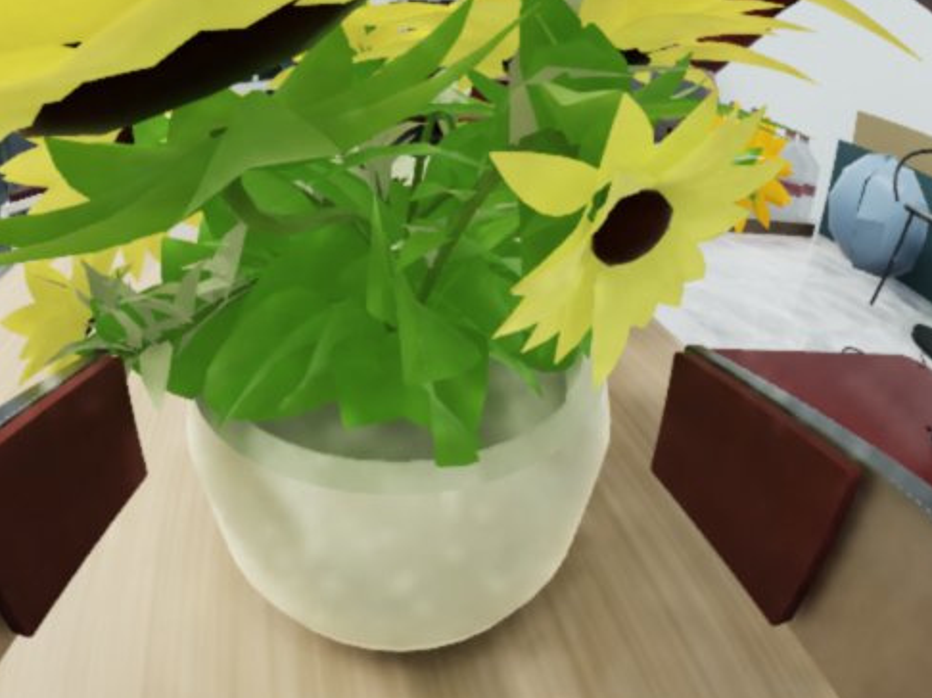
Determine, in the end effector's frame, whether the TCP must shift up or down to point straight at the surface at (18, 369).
Down
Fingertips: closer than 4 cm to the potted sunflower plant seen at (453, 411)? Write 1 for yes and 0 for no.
1
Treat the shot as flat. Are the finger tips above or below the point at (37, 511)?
Above
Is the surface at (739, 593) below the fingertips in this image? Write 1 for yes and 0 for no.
1
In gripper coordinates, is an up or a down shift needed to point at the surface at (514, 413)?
Down
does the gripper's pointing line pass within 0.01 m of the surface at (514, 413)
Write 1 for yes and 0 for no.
0
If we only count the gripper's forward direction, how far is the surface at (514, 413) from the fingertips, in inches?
1.2 in
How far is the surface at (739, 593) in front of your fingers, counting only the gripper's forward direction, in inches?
0.8 in
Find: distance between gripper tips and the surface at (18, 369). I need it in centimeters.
27.9 cm
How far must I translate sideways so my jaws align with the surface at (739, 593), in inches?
Right by 4.4 in
